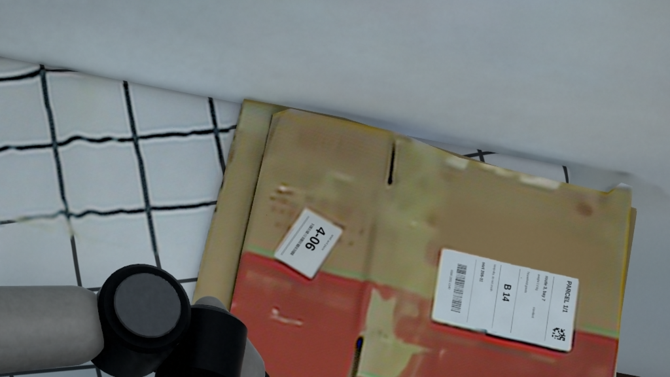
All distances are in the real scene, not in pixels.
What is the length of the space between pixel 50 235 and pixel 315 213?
239 millimetres

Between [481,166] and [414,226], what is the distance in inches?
3.59

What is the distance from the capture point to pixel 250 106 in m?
2.222

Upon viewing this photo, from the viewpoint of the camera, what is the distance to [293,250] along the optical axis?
2150 mm

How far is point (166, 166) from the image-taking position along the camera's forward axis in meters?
2.193

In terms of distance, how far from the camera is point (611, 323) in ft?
7.076

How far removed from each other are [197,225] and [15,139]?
18.4 centimetres

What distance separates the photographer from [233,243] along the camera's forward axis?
7.088ft

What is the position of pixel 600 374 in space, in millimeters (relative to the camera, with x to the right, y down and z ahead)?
(236, 166, 2133)

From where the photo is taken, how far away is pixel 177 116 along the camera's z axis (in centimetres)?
221.7

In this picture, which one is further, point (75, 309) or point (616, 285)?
point (616, 285)

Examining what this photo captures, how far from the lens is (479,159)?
2243mm

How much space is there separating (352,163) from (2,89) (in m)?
0.328

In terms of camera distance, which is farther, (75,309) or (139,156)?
(139,156)

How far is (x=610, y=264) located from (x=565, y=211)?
0.065 meters

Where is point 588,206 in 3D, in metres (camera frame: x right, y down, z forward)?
(0.234, 0.017, 2.209)

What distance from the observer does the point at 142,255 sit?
2.150 m

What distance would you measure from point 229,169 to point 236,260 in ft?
0.298

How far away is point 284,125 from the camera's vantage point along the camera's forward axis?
2.205 metres

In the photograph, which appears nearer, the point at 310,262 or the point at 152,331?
the point at 152,331

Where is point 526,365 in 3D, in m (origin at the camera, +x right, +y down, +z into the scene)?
(0.170, 0.157, 2.127)
